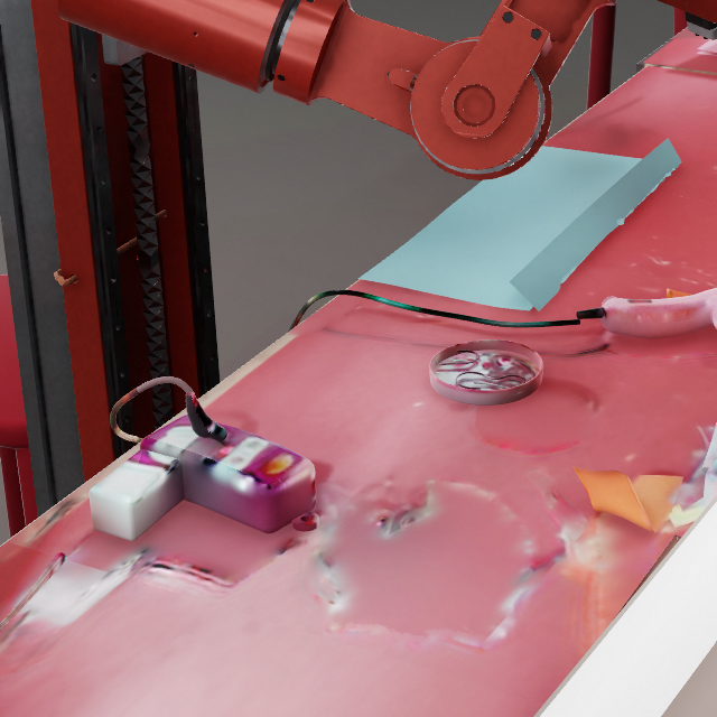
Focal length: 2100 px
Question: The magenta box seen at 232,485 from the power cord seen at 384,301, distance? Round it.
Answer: 1 foot

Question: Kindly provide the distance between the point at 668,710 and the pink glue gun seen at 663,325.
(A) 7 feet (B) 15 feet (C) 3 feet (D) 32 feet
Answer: (C)

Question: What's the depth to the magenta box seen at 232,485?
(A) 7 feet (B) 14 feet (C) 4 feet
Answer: (C)

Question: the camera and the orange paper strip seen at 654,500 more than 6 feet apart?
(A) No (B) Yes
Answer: (A)

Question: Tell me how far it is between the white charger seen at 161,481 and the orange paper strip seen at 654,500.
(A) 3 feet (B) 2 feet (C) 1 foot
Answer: (C)

